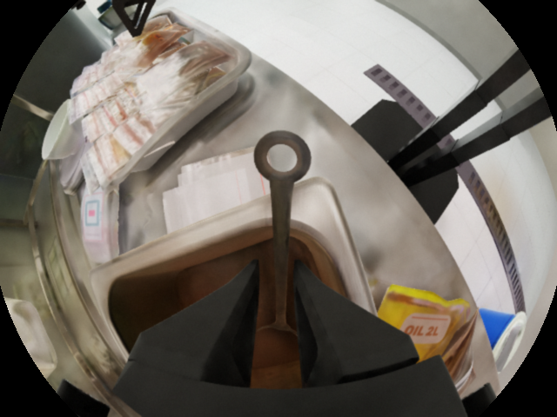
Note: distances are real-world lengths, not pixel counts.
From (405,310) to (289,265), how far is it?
12.1 centimetres

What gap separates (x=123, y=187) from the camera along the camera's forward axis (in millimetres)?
218

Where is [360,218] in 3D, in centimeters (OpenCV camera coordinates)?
(8.2, 1.0, 18.6)

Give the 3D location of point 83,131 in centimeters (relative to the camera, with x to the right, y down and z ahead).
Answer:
(-26.9, -10.7, 16.6)

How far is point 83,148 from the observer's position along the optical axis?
210 millimetres

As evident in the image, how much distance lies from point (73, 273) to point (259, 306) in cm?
26.6

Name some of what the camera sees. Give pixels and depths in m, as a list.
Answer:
- steel rack [90, 307]: 0.154 m
- white bowl [68, 135]: 0.168 m
- filled sauce sachet [194, 56]: 0.165 m
- tray [160, 137]: 0.157 m
- long handled spoon [282, 201]: 0.072 m

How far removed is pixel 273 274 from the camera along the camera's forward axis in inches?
6.44

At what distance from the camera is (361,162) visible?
7.54 inches

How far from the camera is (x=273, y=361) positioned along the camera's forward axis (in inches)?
6.00

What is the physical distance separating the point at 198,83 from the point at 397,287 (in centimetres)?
27.1

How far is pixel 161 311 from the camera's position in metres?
0.137

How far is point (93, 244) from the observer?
0.612 ft

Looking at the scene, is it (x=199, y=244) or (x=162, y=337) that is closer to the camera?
(x=162, y=337)

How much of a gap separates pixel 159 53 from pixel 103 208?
0.719 ft

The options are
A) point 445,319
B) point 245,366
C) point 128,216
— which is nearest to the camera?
point 245,366

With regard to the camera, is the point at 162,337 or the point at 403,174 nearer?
the point at 162,337

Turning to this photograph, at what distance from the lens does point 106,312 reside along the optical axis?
0.281 ft
